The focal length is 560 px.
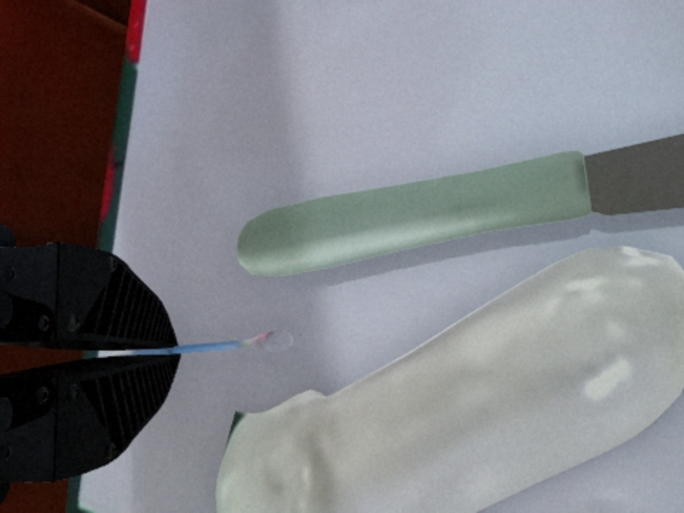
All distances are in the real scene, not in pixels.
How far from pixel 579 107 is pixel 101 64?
267 mm

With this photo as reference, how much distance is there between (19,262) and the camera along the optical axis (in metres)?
0.114

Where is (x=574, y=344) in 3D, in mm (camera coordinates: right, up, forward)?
(46, -17, 110)

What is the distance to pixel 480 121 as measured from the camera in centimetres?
14.0

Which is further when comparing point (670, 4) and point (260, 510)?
point (260, 510)

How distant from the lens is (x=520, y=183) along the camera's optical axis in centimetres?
12.3

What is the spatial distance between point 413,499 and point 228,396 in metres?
0.073

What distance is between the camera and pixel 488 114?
139 millimetres

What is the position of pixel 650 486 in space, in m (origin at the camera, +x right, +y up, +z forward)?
(0.061, -0.046, 0.111)

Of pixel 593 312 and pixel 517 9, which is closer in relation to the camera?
pixel 593 312

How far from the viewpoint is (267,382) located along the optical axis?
0.557 feet

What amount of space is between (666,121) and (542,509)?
3.40 inches

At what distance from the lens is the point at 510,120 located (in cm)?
13.5

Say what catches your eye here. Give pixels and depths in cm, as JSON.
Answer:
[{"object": "knife", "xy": [408, 223], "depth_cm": 13.7}]

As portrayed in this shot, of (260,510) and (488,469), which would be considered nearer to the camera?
(488,469)

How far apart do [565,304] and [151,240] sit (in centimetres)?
15.1

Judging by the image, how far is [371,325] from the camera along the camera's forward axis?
0.151m

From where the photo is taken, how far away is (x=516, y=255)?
0.131 metres
